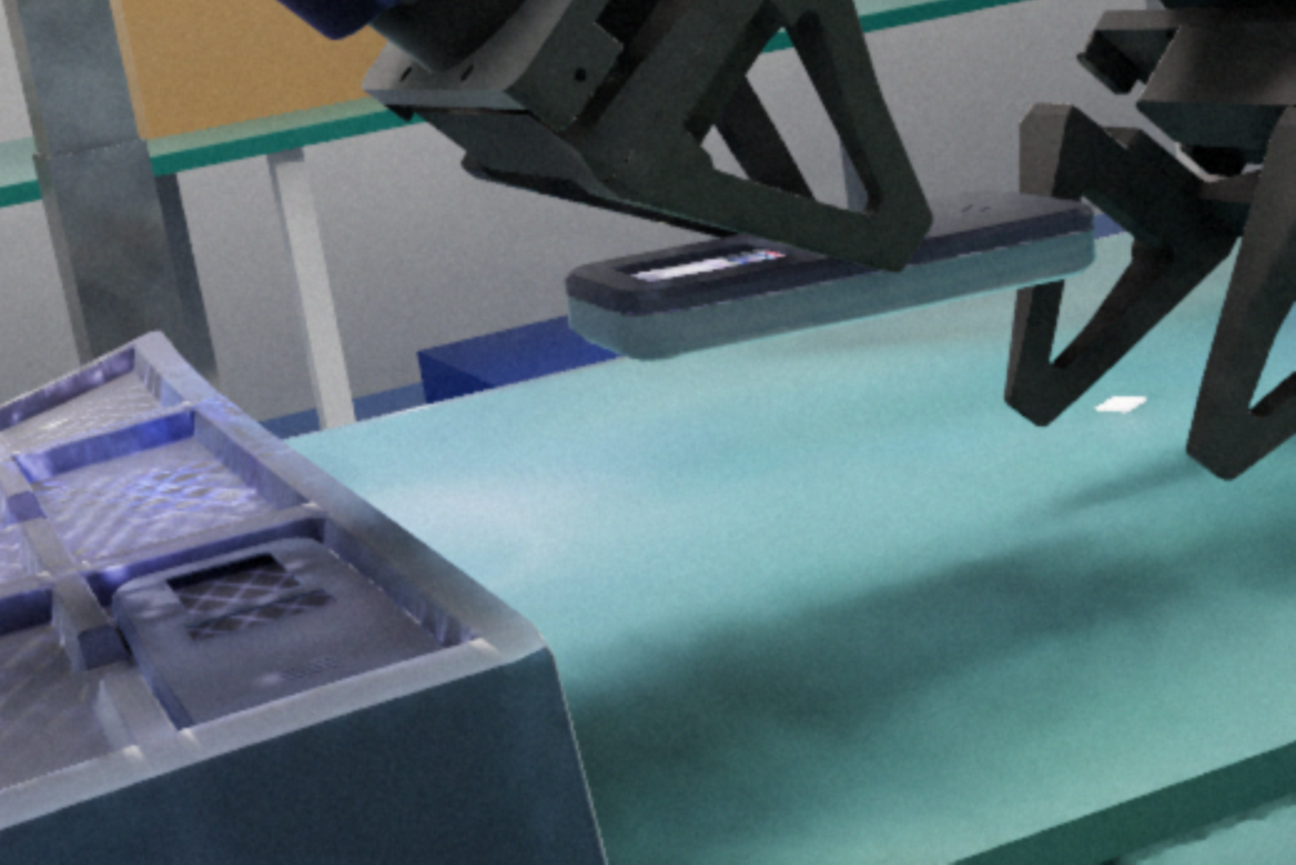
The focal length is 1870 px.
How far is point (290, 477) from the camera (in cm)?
44.7
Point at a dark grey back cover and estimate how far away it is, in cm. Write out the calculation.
Position in the image: (190, 686)
Edges: (137, 660), (378, 586)
Span in the image = √((378 - 137)² + (660 - 586)²) = 252 px
Actual span ≈ 4.7 cm
Distance = focal length × actual span / span in the image = 1870 × 4.7 / 252 = 34.9 cm
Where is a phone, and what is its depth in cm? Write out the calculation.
Position in the image: (960, 270)
Edges: (576, 332), (1088, 266)
Span in the image = √((1088 - 576)² + (332 - 266)²) = 516 px
Actual span ≈ 11.5 cm
Distance = focal length × actual span / span in the image = 1870 × 11.5 / 516 = 41.7 cm
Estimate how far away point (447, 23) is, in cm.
36.1
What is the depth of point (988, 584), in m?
0.441
